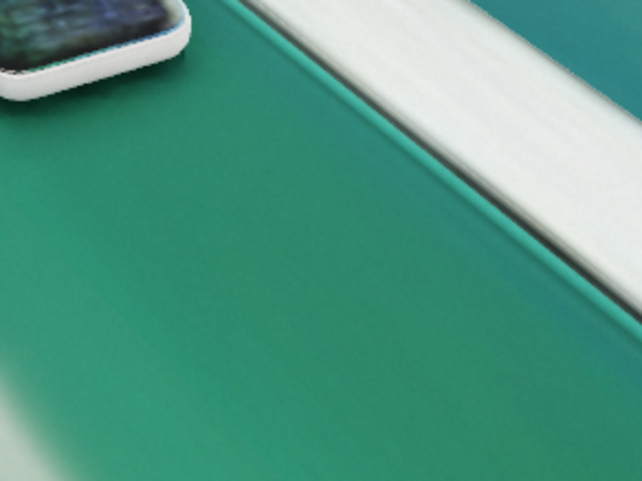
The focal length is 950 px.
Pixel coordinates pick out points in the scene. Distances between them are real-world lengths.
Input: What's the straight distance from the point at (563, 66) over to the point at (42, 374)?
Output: 14.2 cm
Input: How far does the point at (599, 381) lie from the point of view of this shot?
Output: 18.0 cm
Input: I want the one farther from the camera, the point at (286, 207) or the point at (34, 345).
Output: the point at (286, 207)
